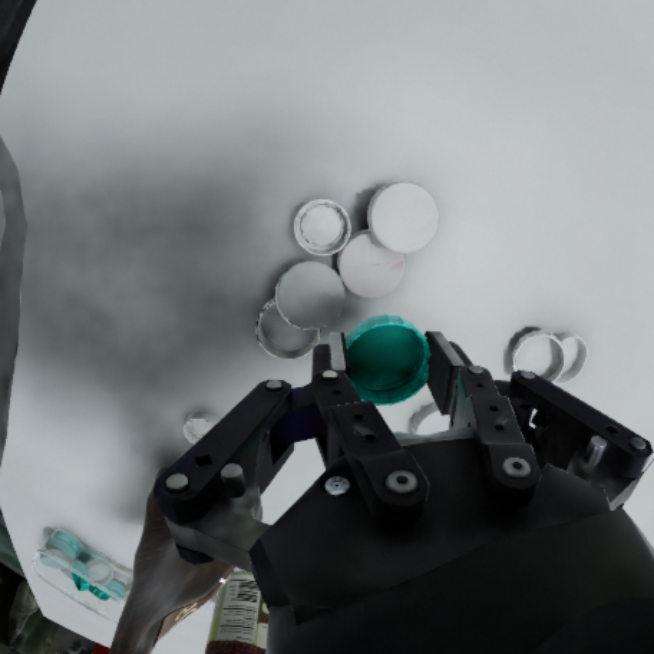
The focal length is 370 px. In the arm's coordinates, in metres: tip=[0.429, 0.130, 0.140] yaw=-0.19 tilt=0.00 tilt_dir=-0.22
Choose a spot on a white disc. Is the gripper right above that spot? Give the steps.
White disc: at (413, 228)
Going straight down, the gripper lands at: (365, 305)
Offset right in the image ≈ 0.022 m
Offset up in the image ≈ 0.051 m
Image right, in the arm's axes = (cos(yaw), sin(yaw)) = (cos(-0.19), sin(-0.19)) = (0.982, -0.189)
Image up, in the arm's axes = (-sin(yaw), cos(yaw)) = (0.189, 0.982)
Move = offset right × image right + offset up × image up = 0.022 × (0.982, -0.189) + 0.051 × (0.189, 0.982) = (0.031, 0.046) m
Target = tip + move = (0.429, 0.130) + (0.031, 0.046) = (0.460, 0.176) m
Distance to move = √(0.031² + 0.046²) = 0.055 m
Lined up (within 0.02 m)? 0.055 ≥ 0.02, so no
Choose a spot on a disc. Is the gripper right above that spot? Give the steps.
Disc: at (316, 301)
Going straight down, the gripper lands at: (365, 305)
Offset right in the image ≈ -0.030 m
Offset up in the image ≈ 0.009 m
Image right, in the arm's axes = (cos(yaw), sin(yaw)) = (cos(-0.19), sin(-0.19)) = (0.982, -0.189)
Image up, in the arm's axes = (-sin(yaw), cos(yaw)) = (0.189, 0.982)
Move = offset right × image right + offset up × image up = -0.030 × (0.982, -0.189) + 0.009 × (0.189, 0.982) = (-0.028, 0.015) m
Target = tip + move = (0.429, 0.130) + (-0.028, 0.015) = (0.401, 0.145) m
Distance to move = √((-0.028)² + 0.015²) = 0.032 m
Lined up (within 0.02 m)? 0.032 ≥ 0.02, so no
